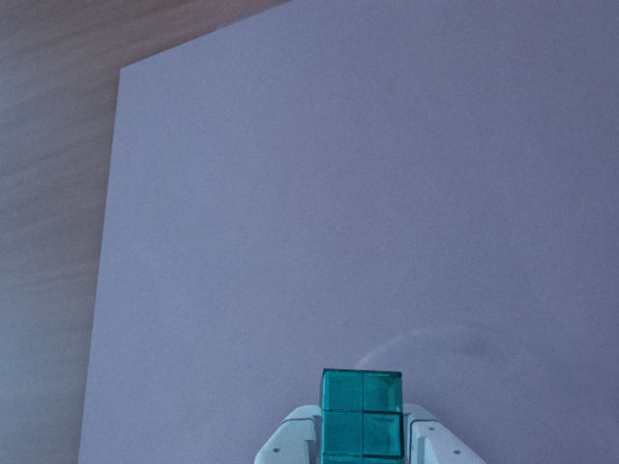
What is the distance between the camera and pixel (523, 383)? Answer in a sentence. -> Measured from the camera, pixel (523, 383) is 17 cm away.
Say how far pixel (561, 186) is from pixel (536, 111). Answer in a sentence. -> Between pixel (561, 186) and pixel (536, 111), the distance is 3 cm.
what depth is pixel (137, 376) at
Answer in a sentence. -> Seen from the camera, pixel (137, 376) lies at a depth of 24 cm.
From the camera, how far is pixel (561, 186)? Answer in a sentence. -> The camera is separated from pixel (561, 186) by 18 cm.
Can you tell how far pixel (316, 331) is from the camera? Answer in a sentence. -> From the lens, pixel (316, 331) is about 21 cm away.
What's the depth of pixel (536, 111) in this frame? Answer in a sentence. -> Pixel (536, 111) lies at roughly 20 cm from the camera.
